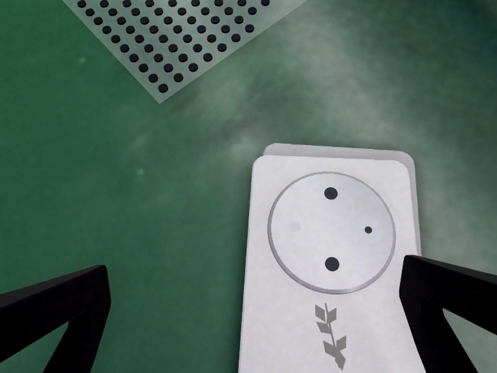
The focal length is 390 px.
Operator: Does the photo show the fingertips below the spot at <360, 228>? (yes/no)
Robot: Yes.
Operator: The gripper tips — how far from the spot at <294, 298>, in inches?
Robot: 2 in.
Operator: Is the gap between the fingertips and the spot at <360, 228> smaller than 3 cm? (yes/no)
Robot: No.
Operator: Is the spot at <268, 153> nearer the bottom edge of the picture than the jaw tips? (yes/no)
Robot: No.
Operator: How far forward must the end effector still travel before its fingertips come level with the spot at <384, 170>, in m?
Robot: 0.07 m.
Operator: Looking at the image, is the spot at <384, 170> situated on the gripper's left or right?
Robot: Right.
